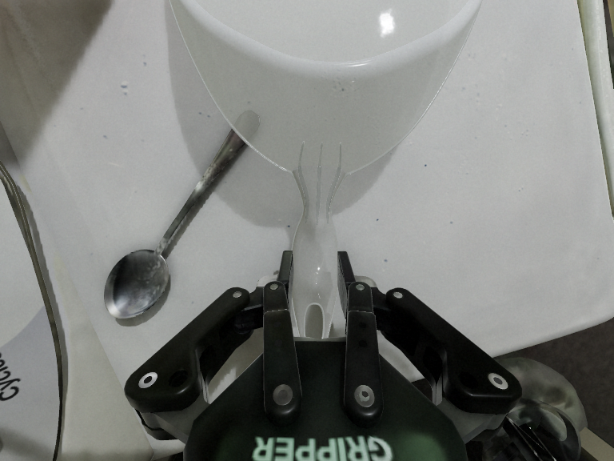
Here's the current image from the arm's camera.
The camera sees the metal spoon @ (142, 270) at a depth of 186 mm.
In the real scene, the metal spoon @ (142, 270) and the point at (492, 114) are separated by 302 mm, point to point.
The range from the camera to the point at (492, 114) is 183 mm.
Along the camera's viewing axis, the point at (489, 34) is 178 mm out.
Measured from the camera, the point at (125, 296) is 182 mm away.
The depth of the point at (82, 354) is 180 mm.
From where the picture was taken, the point at (452, 250) is about 192 mm away.
